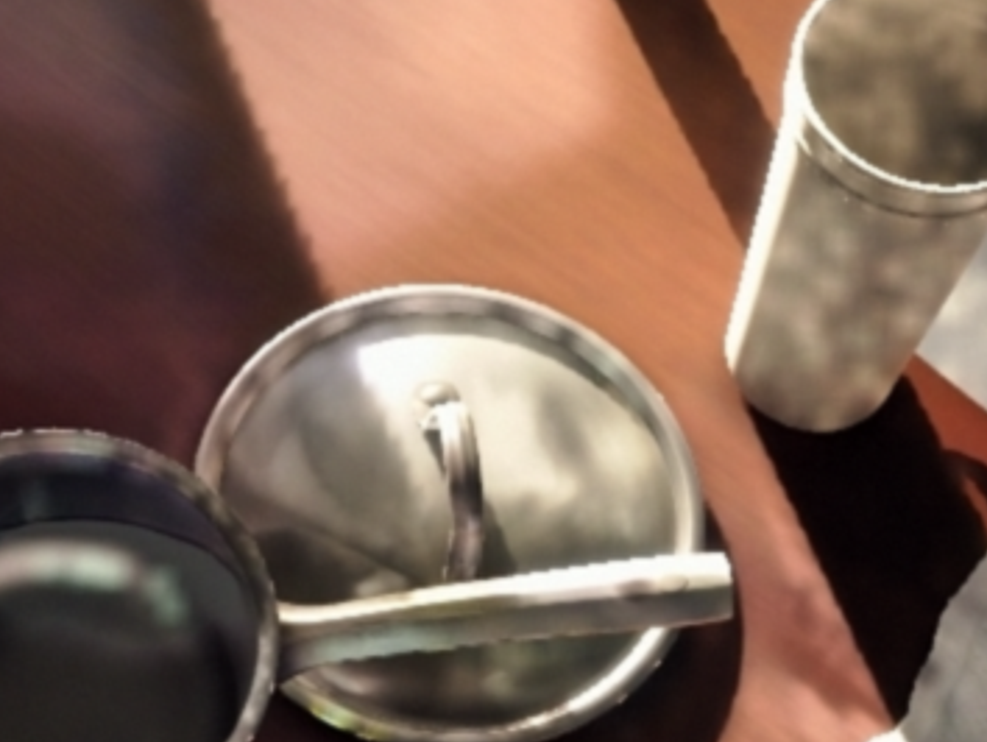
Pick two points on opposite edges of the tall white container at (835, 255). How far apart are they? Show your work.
Physical span ≈ 8.0 cm
Edge pixels: (779, 133), (970, 260)
Span in the image = √((970 − 779)² + (260 − 133)²) = 229 px
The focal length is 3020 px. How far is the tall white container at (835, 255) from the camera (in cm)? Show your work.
Distance = focal length × physical span / span in the image = 3020 × 8.0 / 229 = 105.5 cm
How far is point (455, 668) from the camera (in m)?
1.101
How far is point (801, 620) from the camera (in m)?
1.130
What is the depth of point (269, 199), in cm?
120.0
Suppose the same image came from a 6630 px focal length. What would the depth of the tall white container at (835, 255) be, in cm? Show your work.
Distance = focal length × physical span / span in the image = 6630 × 8.0 / 229 = 231.6 cm
